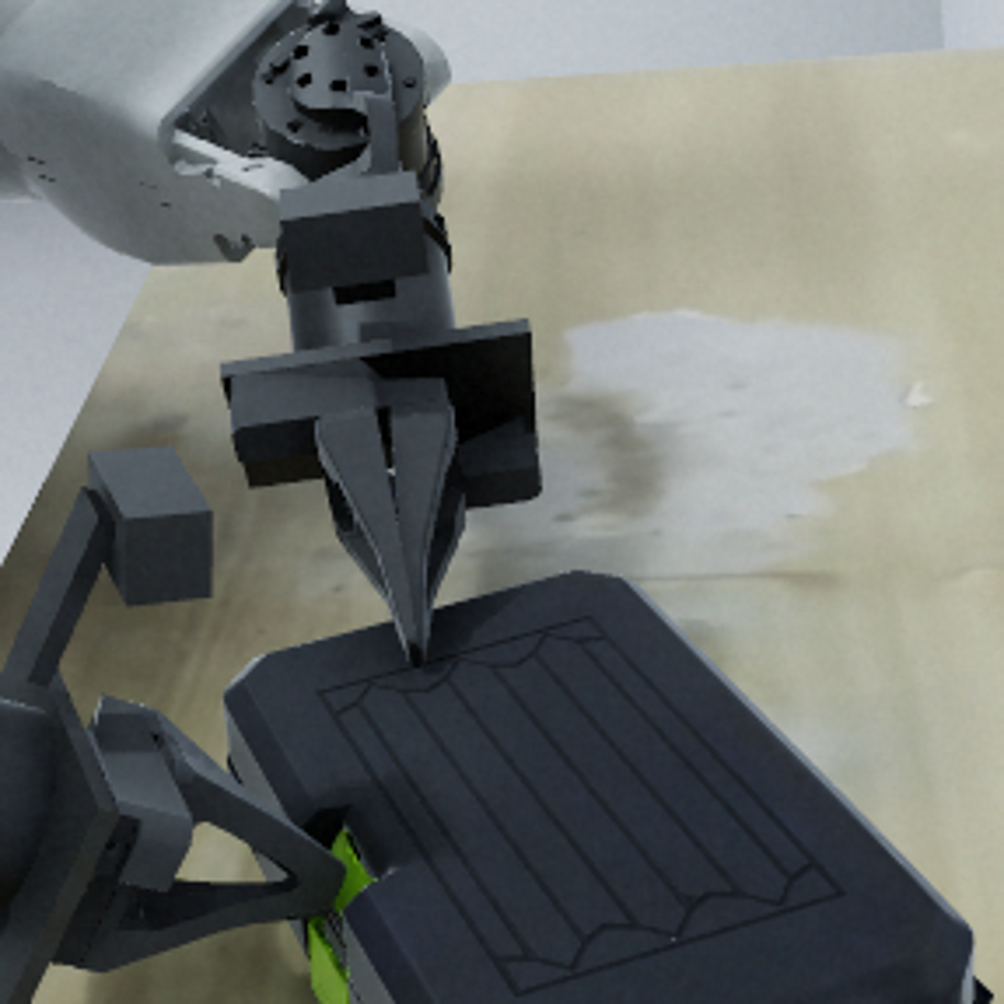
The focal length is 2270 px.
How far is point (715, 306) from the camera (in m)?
1.104
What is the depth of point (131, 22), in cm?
85.3
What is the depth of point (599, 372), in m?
1.052
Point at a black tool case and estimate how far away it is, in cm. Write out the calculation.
Location: (659, 869)
Edge pixels: (312, 989), (856, 804)
Apparent size = sqrt((856 - 312)^2 + (989 - 804)^2) = 575 px
Actual size: about 16.7 cm
Distance from the camera = focal length * actual size / apparent size = 2270 * 16.7 / 575 = 65.9 cm
